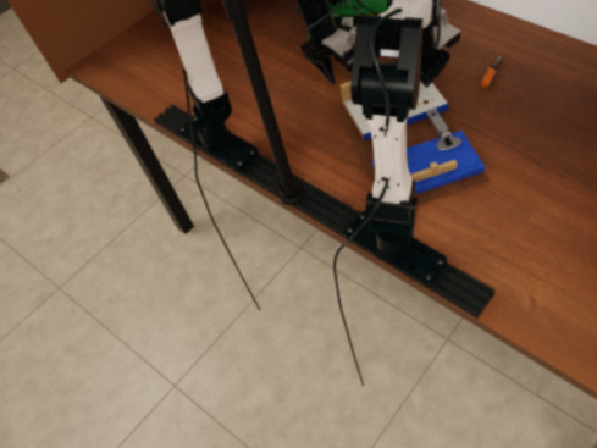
What distance is point (286, 249) from the camera at? I need it in metres.
It's about 2.12 metres away.
Which one's further back, the blue rectangular board at (460, 162) or point (440, 361)?
Point (440, 361) is further away.
What's the camera's distance to point (386, 409)? I need it in metres.
1.74 metres from the camera.
how much further is point (231, 55) than point (346, 194) from the cam
I need it in metres.
Just about 0.33 metres.
Give me the depth of point (335, 232). I need it in metres.
Maybe 1.21 metres.
